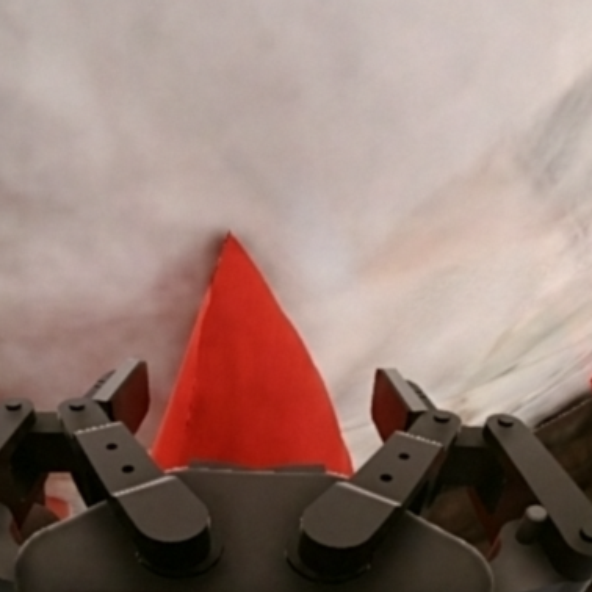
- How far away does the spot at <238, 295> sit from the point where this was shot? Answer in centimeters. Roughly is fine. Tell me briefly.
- Approximately 15 cm.
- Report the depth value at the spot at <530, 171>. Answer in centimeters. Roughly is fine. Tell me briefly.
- Looks like 18 cm.
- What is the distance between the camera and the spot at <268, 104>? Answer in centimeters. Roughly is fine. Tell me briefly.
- The spot at <268, 104> sits about 12 cm away.
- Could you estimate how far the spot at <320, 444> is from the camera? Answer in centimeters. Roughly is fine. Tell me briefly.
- 19 cm, roughly.
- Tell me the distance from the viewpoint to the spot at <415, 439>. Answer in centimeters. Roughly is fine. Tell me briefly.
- Looks like 9 cm.
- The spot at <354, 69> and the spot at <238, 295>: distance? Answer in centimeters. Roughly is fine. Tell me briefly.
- Around 10 cm, point to point.
